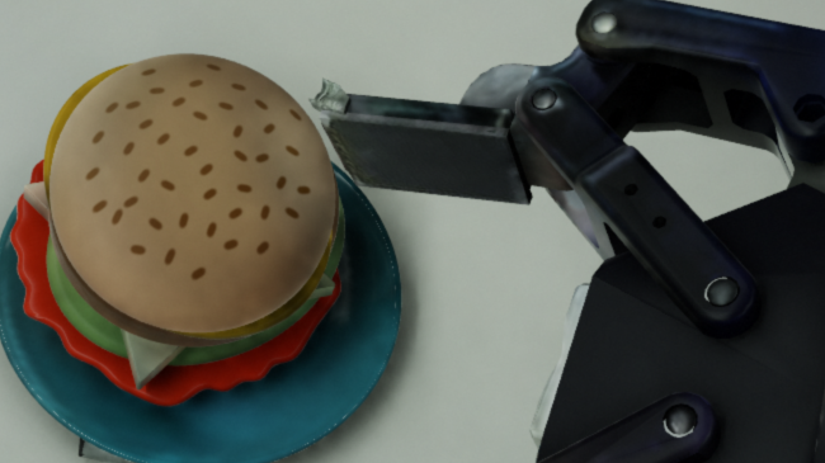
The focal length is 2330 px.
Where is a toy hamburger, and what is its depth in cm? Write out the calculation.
Pixel: (192, 192)
Endpoints: (91, 365), (278, 85)
Size in pixels = √((278 - 91)² + (365 - 85)²) = 337 px
Physical size ≈ 8.0 cm
Distance from the camera = focal length × physical size / size in pixels = 2330 × 8.0 / 337 = 55.3 cm
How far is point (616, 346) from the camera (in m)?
0.402
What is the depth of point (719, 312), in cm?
39.1
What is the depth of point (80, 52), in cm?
60.4
